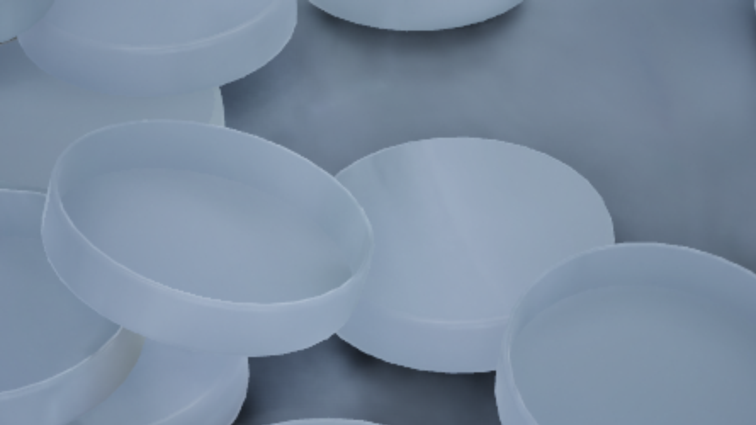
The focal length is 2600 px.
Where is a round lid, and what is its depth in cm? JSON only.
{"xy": [281, 267], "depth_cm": 41.6}
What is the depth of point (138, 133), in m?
0.425
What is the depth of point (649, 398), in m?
0.404
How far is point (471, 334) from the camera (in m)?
0.414
